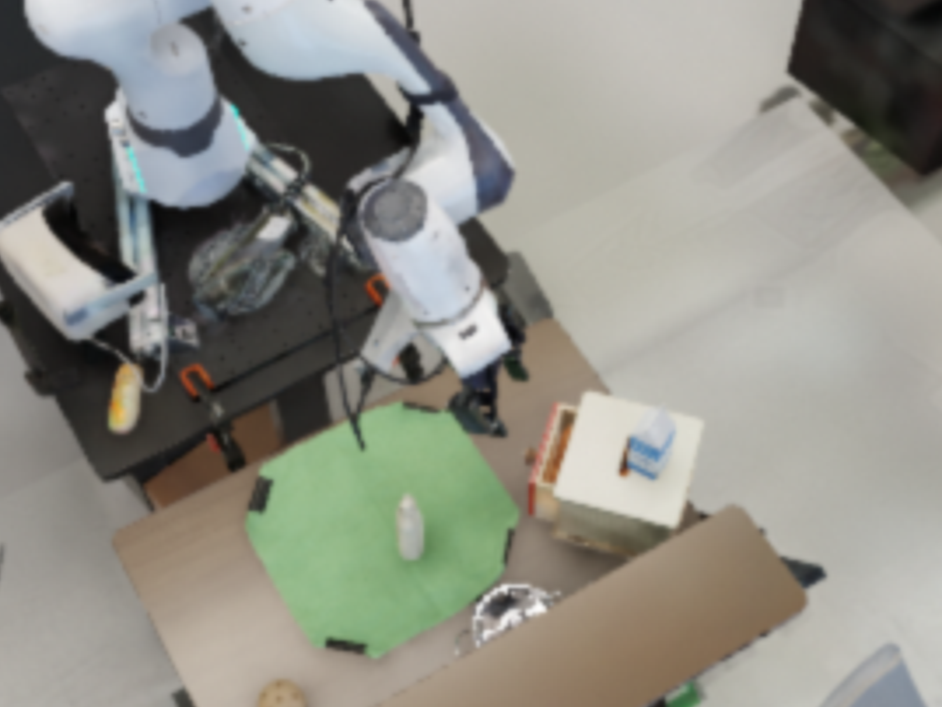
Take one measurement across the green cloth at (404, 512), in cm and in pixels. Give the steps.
True size ≈ 29.5 cm
Opposite edges: (277, 586), (488, 465)
Size in the image = √((488 - 277)² + (586 - 465)²) = 243 px
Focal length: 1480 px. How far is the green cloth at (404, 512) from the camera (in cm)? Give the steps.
Distance from the camera = focal length · true size / size in the image = 1480 · 29.5 / 243 = 179.7 cm
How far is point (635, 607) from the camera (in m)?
1.624
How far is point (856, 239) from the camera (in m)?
2.951
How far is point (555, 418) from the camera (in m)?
1.777
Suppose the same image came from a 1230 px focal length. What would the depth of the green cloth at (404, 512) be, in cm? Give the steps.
Distance from the camera = focal length · true size / size in the image = 1230 · 29.5 / 243 = 149.3 cm
